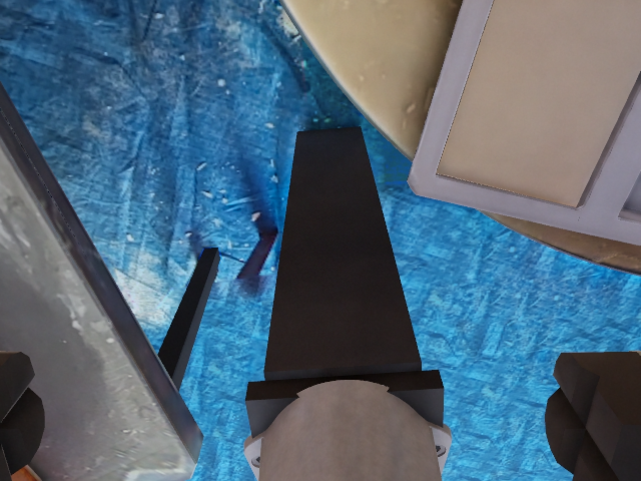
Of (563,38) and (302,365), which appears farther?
(302,365)

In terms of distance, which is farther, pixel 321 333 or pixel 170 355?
pixel 170 355

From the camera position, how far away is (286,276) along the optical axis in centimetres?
62.1

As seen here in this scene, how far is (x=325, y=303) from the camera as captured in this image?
1.852ft

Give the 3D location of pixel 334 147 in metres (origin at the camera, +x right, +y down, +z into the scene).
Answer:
(0.026, -0.181, 1.045)

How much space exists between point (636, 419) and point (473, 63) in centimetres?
31.0

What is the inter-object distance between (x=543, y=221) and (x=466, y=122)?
0.093 m

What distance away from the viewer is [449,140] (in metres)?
0.359

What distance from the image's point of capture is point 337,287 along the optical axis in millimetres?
591

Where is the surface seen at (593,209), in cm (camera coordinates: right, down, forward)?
(19.0, -2.1, 37.3)

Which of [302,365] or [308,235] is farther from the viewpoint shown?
[308,235]

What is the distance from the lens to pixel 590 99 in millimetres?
342

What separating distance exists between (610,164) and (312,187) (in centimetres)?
54.7

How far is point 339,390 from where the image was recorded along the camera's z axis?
44.8 centimetres

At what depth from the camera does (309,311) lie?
0.554 metres

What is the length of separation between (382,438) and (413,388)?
0.056 metres

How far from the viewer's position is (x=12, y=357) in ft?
0.246

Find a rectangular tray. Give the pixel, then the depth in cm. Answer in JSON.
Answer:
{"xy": [615, 183], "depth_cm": 36.4}
